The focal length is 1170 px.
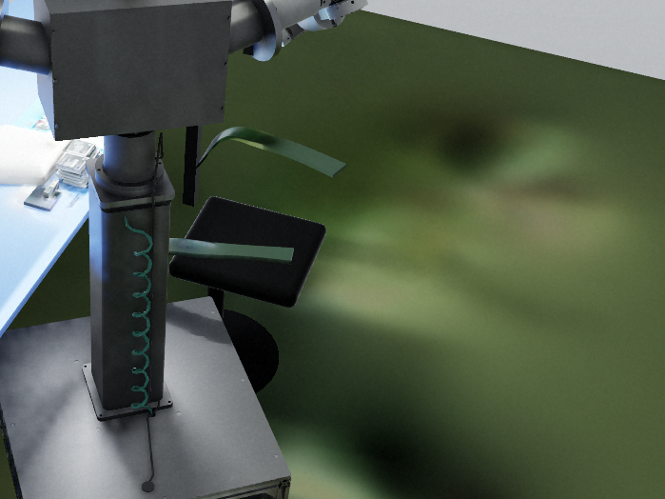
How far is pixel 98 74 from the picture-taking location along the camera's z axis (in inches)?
81.12

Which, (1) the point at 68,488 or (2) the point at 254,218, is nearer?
(1) the point at 68,488

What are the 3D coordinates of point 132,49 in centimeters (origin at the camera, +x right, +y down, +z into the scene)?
(-35.1, -35.1, 205.3)

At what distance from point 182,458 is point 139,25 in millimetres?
1008

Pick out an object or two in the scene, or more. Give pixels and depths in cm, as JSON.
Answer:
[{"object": "office chair", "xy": [263, 268], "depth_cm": 306.7}]

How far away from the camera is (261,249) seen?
9.384ft

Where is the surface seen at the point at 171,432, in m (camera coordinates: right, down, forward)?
(-0.362, 0.412, 2.625)

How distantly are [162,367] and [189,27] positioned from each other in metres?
0.863

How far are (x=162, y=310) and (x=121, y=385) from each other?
0.223 m

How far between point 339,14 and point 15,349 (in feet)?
3.719

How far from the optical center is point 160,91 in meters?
2.131

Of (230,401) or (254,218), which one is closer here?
(230,401)

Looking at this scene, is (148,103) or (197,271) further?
(197,271)

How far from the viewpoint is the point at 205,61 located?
2.125 meters

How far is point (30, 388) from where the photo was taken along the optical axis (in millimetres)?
2677

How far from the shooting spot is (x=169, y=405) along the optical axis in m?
2.675

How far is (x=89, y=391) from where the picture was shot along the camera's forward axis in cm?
267.3

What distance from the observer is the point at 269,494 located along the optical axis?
2592mm
